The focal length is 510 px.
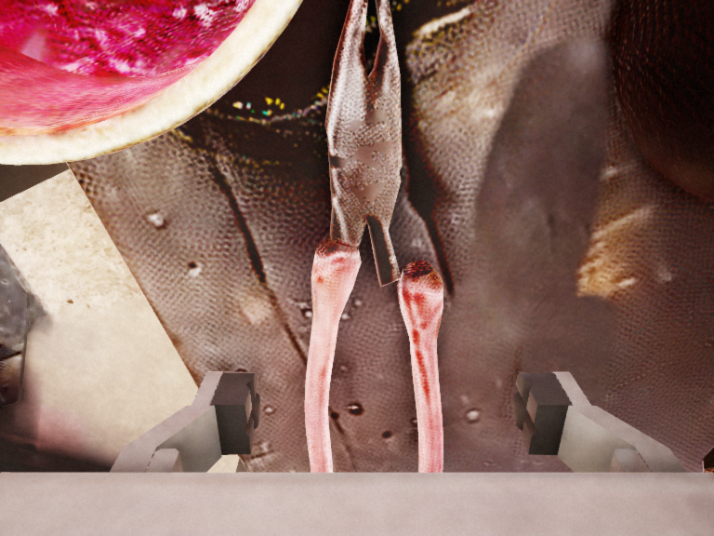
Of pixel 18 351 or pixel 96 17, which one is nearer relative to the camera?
pixel 96 17

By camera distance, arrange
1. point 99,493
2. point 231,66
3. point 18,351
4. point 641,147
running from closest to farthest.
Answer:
point 231,66 < point 99,493 < point 641,147 < point 18,351

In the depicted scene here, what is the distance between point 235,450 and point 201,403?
0.02 m

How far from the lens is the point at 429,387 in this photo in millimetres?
203

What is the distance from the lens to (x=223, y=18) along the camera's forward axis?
0.13m

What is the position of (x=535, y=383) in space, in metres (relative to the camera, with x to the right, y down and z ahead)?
(0.051, 0.033, 0.145)

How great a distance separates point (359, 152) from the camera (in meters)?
0.17

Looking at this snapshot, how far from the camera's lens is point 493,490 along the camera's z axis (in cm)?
9.9

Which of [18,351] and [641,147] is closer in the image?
[641,147]

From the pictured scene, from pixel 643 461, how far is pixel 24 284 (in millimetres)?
1258

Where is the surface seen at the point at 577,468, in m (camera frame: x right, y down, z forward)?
(0.060, 0.054, 0.138)

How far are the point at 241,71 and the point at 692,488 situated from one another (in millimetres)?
113

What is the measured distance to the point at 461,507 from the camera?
96 millimetres

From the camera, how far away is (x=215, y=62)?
7.7 cm

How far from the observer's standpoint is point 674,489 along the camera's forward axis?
99 millimetres

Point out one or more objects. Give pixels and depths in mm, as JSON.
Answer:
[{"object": "red handled pliers", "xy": [361, 98], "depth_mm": 165}]

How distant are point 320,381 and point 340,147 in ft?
0.30

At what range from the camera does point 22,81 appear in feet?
0.36
